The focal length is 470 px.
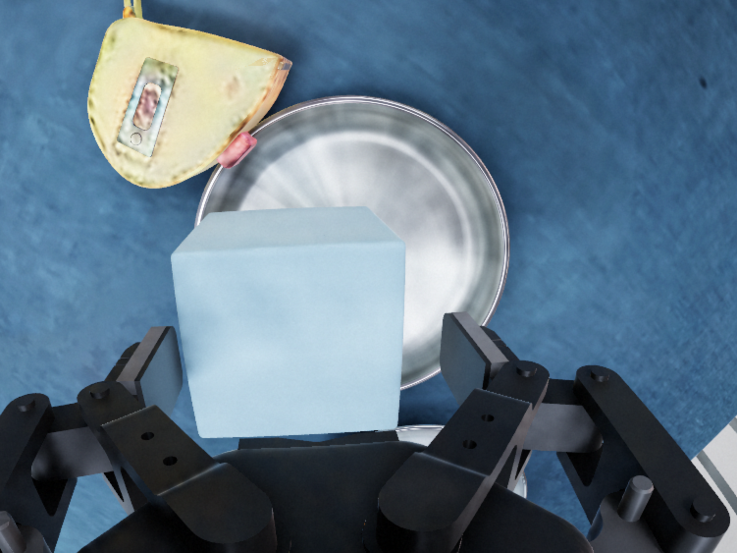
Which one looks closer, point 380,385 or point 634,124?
point 380,385

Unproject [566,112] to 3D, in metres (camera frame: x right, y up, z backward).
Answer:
(0.090, 0.073, -0.190)

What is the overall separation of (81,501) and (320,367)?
10.83 inches

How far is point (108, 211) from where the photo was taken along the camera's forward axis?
20.2cm

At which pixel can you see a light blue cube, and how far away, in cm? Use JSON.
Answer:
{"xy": [302, 352], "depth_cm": 14.3}

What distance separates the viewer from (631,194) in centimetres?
20.3

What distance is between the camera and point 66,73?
0.18 metres

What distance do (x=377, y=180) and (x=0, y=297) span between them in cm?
22.6

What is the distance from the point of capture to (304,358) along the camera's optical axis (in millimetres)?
144

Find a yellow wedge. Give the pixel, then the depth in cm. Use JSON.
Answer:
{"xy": [168, 106], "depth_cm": 15.5}

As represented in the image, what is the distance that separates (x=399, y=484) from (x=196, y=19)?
195 mm

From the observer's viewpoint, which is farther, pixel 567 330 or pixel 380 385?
pixel 567 330

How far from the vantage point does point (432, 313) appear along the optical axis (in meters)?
0.22

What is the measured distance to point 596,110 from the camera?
0.19m

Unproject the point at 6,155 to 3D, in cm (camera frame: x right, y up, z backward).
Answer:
(-18.7, 6.6, -18.8)

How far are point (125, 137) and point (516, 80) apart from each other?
0.16 m

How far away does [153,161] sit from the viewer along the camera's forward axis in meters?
0.16

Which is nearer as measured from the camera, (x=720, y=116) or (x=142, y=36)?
(x=142, y=36)

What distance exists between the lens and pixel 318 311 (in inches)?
5.50
